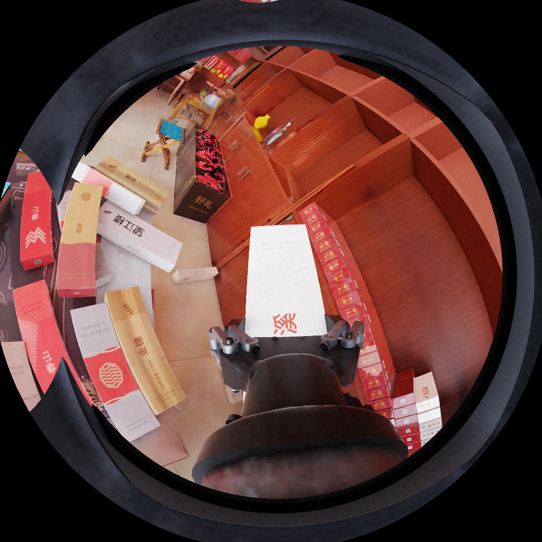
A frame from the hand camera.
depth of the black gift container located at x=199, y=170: 109.9 cm.
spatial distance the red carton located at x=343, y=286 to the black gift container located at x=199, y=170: 111.6 cm.
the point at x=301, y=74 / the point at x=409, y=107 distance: 94.7 cm.
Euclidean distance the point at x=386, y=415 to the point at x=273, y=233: 75.9 cm.
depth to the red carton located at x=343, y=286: 69.6 cm.
